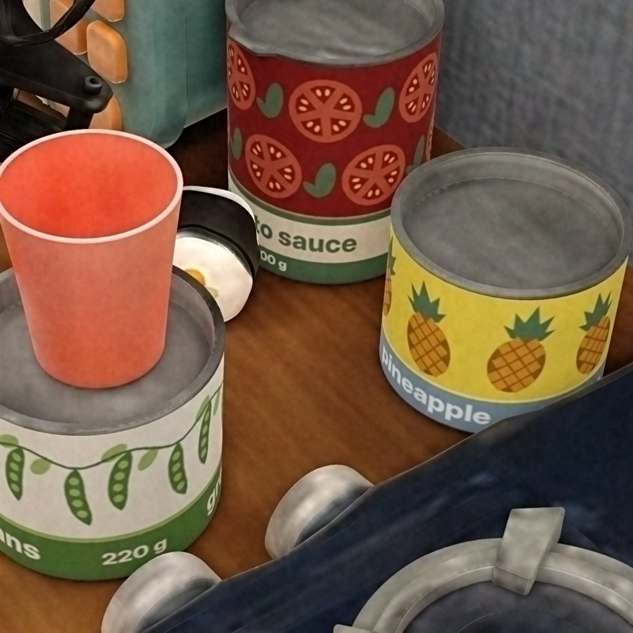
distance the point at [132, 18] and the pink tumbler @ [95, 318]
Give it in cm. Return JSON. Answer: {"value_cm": 13.7}
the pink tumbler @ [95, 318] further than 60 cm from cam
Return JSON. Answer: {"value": false}
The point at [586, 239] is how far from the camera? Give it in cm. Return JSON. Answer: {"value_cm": 43.6}
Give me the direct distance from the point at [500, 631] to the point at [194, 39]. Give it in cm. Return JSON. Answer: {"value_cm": 21.9}
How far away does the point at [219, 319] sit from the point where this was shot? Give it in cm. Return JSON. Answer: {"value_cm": 38.9}
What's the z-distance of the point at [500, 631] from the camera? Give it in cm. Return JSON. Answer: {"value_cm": 32.7}
